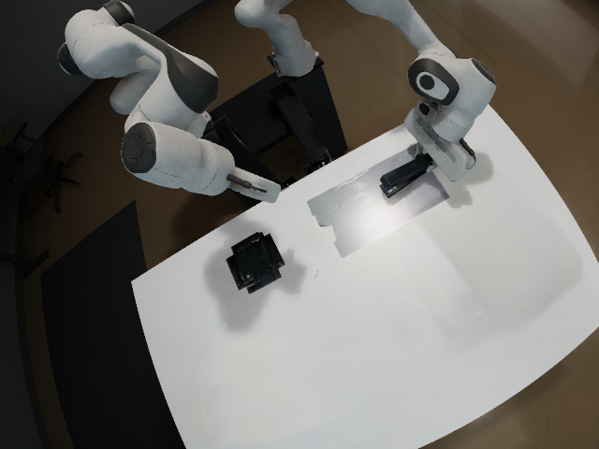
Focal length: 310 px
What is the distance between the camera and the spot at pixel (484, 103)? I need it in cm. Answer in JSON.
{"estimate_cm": 50.5}
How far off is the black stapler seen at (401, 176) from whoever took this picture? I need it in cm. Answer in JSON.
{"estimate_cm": 70.1}
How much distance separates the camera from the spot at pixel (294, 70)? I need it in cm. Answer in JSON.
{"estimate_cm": 106.4}
